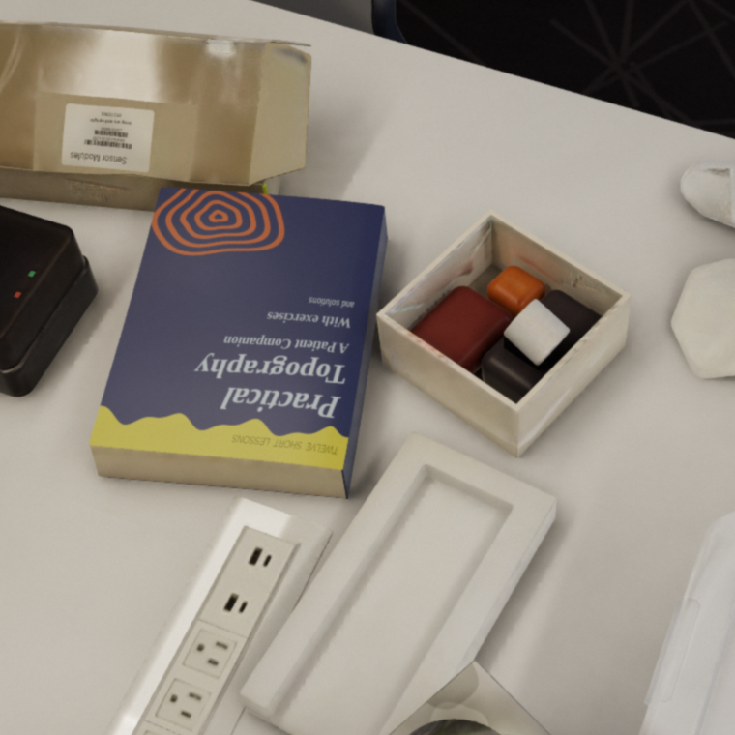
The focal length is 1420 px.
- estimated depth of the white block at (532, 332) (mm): 976
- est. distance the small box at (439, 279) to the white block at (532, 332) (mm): 104
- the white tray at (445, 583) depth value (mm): 947
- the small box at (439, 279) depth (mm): 1051
